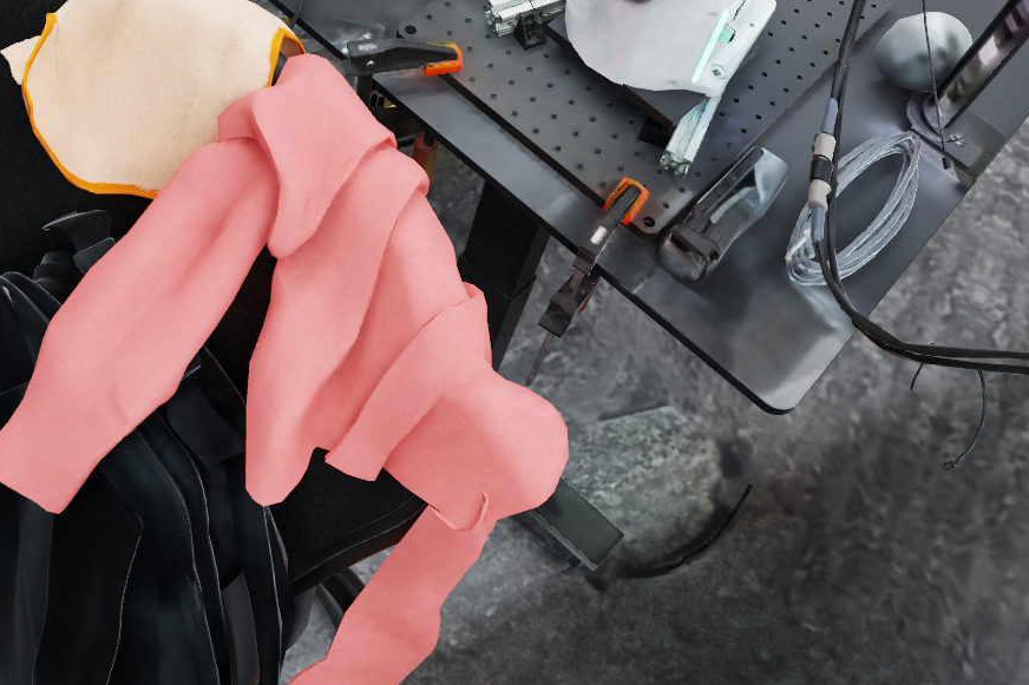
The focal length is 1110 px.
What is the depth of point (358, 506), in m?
0.725
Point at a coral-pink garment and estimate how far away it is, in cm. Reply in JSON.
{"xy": [306, 158], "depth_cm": 66.2}
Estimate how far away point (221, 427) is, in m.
0.679
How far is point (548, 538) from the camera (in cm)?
156.3
